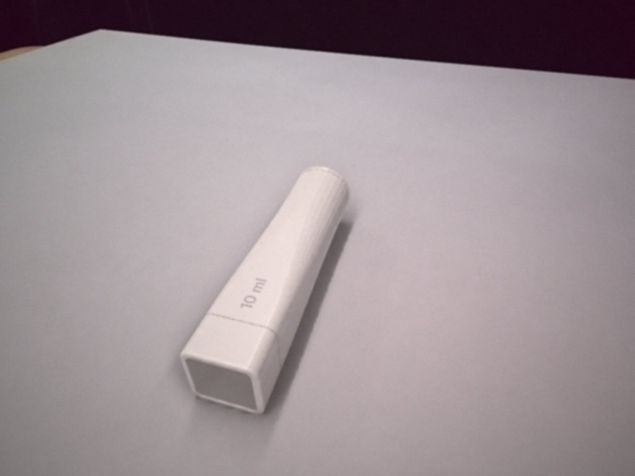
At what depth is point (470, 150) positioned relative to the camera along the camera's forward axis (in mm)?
216

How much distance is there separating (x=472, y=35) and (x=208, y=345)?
1.178 metres

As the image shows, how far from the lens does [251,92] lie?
282 millimetres

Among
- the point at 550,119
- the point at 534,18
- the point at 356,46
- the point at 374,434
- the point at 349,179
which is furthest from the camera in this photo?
the point at 356,46

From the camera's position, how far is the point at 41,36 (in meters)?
1.088

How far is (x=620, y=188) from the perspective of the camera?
0.188 metres

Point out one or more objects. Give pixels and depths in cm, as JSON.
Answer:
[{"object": "white tube", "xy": [241, 353], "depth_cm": 9.5}]

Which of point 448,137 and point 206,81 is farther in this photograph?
point 206,81

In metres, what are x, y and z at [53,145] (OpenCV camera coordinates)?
(-0.139, -0.048, 0.219)

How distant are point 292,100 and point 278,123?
0.038m

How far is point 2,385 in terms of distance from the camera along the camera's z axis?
0.111 metres

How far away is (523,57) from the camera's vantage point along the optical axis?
3.499 feet

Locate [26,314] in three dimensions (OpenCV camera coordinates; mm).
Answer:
(-90, 24, 130)

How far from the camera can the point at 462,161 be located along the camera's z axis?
20.7 cm

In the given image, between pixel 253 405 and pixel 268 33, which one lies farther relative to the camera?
pixel 268 33

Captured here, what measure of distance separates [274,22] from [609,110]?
1016mm

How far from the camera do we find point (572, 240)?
159 millimetres

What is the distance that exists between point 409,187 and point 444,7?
106.8cm
